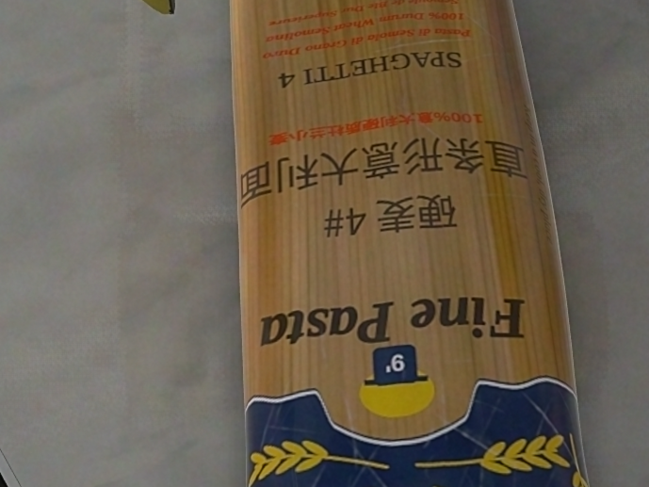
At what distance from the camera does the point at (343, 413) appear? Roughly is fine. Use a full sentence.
The point at (343, 413) is at a depth of 45 cm.

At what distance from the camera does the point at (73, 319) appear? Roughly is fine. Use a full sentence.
The point at (73, 319) is at a depth of 51 cm.

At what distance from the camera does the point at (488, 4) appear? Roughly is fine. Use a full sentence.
The point at (488, 4) is at a depth of 53 cm.

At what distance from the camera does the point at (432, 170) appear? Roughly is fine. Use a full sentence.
The point at (432, 170) is at a depth of 49 cm.

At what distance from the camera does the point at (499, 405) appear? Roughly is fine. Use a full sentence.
The point at (499, 405) is at a depth of 45 cm.

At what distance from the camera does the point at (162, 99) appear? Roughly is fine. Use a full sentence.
The point at (162, 99) is at a depth of 55 cm.

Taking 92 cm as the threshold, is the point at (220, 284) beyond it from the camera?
Nope

